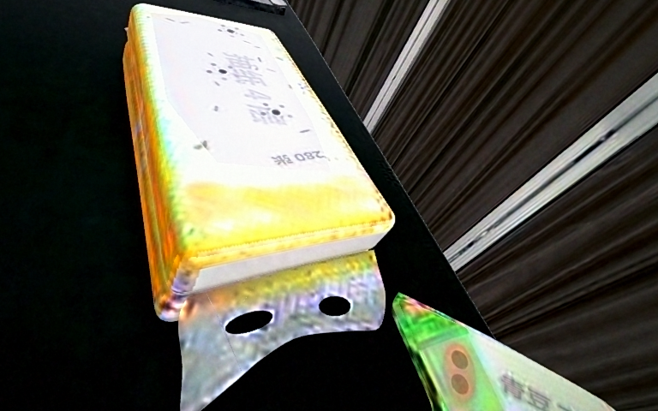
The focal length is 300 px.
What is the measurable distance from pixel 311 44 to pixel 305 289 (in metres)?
0.46

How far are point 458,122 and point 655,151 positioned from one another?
1.203ft

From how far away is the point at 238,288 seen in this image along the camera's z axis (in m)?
0.17

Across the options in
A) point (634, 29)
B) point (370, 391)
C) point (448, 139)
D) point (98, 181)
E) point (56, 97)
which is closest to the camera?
point (370, 391)

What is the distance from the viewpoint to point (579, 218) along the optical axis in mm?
565

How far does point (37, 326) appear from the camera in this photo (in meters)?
0.15

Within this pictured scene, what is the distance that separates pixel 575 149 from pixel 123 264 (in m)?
0.70

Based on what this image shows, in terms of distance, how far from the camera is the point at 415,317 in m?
0.21

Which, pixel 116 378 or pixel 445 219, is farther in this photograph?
pixel 445 219

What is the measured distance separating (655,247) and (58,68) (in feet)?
2.63

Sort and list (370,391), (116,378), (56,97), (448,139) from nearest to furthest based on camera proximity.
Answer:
(116,378) < (370,391) < (56,97) < (448,139)

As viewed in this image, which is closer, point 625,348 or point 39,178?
point 39,178

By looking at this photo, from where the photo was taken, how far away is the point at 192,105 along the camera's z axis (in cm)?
19.8

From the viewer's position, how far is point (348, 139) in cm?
36.6

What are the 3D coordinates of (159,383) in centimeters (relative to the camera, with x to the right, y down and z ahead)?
(-8.5, 8.9, 15.3)

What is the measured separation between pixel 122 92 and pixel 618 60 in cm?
71.9

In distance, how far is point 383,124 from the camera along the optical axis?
1.01 meters

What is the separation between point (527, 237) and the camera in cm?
64.3

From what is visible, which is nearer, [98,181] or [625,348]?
[98,181]

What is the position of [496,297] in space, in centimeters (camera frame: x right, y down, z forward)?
(39.0, 21.4, 71.0)

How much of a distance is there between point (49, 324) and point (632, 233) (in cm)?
73.0

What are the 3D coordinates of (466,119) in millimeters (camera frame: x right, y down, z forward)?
(337, -211, 747)

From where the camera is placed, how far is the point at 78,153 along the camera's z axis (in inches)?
8.60
